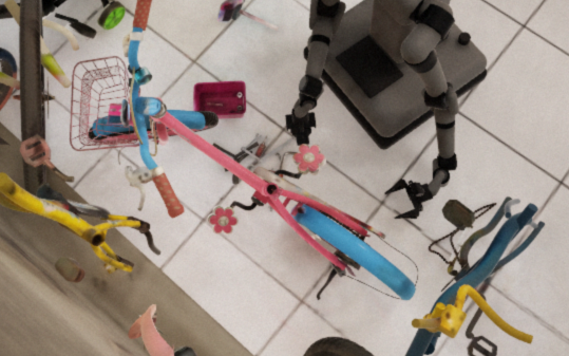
[INFO] the multicoloured saddle @ (234, 4) camera distance: 8.8 ft
[INFO] the pink plastic tray @ (223, 91) camera distance: 8.8 ft
[INFO] the spot at pixel (432, 244) camera distance: 8.0 ft
